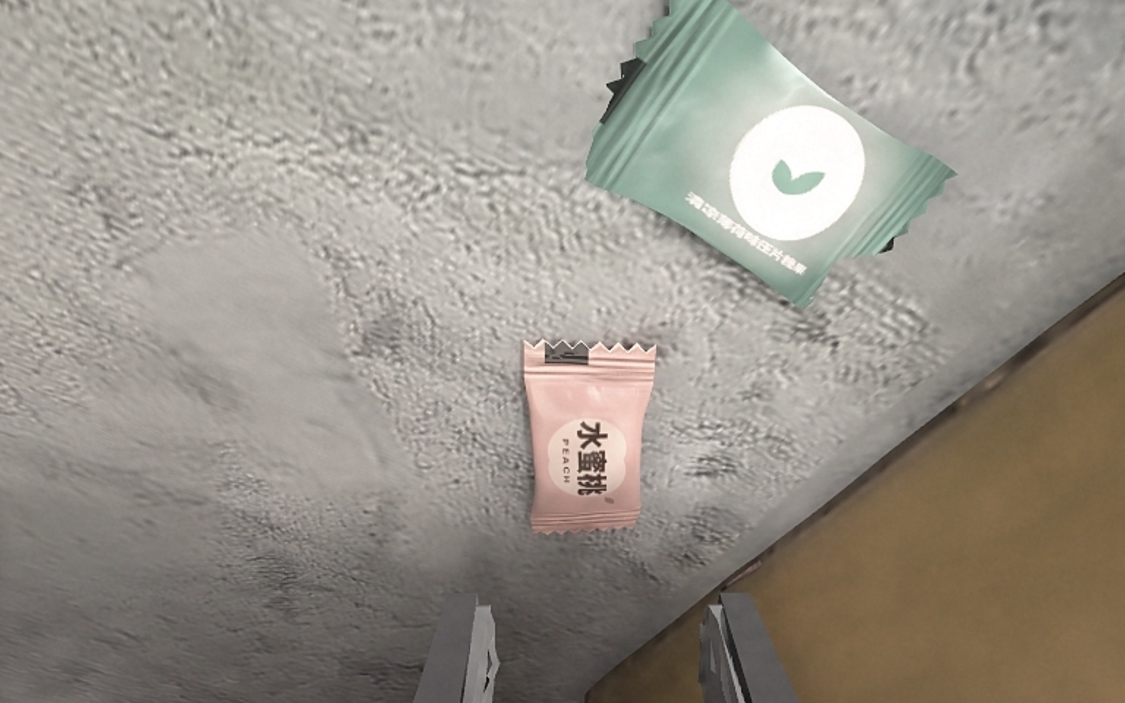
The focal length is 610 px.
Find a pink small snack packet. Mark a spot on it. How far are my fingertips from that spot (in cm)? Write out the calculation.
Where the fingertips would meet: at (597, 637), depth ~ 9.1 cm
Pink small snack packet: at (589, 459), depth ~ 11.3 cm
Forward = object depth - fingertip depth = 11.3 - 9.1 = 2.2 cm
Right of the fingertips ~ 0.0 cm
Down from the fingertips ~ -2.3 cm
Straight-line distance = sqrt(forward**2 + right**2 + down**2) = sqrt(2.2**2 + 0.0**2 + (-2.3)**2) = 3.2 cm
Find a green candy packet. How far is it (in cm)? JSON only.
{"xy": [743, 173], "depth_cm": 8.1}
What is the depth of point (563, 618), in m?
0.155
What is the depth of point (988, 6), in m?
0.072
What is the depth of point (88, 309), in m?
0.101
